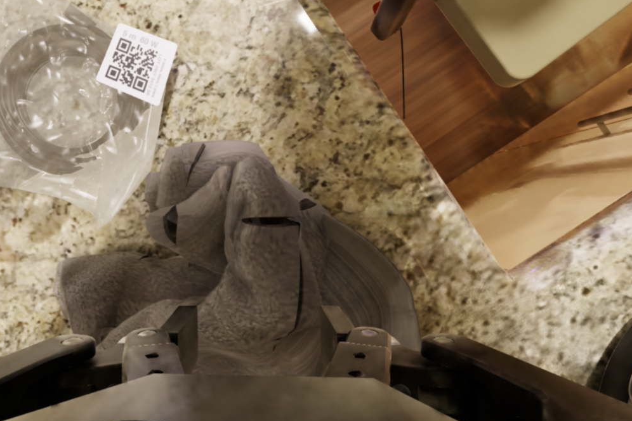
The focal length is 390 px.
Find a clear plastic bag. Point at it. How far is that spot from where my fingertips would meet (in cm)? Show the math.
Where the fingertips would meet: at (258, 328), depth ≈ 15.6 cm
Clear plastic bag: at (79, 80), depth ≈ 32.1 cm
Ahead = object depth − fingertip depth = 32.1 − 15.6 = 16.5 cm
Right of the fingertips ≈ -15.1 cm
Down from the fingertips ≈ -15.9 cm
Straight-line distance = √(ahead² + right² + down²) = √(16.5² + (-15.1)² + (-15.9)²) = 27.4 cm
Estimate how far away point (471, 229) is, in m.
0.335
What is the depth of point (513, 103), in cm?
116.5
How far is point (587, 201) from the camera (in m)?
0.474
